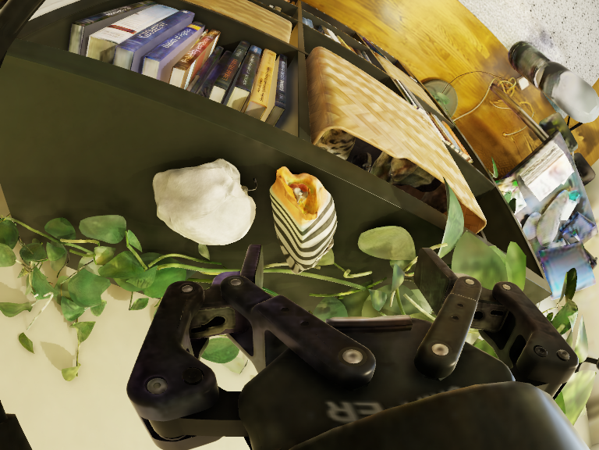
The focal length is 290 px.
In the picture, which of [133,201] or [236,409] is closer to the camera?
[236,409]

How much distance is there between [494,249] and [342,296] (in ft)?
0.851

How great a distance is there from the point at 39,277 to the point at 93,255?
0.152 metres

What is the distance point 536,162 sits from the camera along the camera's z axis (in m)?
1.096

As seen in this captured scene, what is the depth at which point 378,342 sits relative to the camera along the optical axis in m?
0.084

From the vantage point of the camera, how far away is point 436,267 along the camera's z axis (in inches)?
5.26

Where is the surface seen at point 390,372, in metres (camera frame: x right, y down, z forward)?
(0.025, 0.041, 0.072)

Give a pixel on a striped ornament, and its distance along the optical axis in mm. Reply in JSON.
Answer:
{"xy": [317, 220], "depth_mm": 259}

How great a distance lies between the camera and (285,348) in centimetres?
9.9

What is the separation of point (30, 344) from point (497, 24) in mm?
2309

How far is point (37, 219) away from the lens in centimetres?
31.9

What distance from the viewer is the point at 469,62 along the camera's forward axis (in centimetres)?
142.0

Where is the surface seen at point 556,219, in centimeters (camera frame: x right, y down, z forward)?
(161.2, -3.7, 135.2)

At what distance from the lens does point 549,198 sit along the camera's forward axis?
1297 millimetres

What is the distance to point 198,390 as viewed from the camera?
0.201ft

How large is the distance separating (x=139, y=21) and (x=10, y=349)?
57.4 centimetres

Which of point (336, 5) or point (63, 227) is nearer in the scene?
point (63, 227)

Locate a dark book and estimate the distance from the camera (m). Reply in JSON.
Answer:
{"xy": [239, 89], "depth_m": 0.351}

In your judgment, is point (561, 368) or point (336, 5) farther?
point (336, 5)
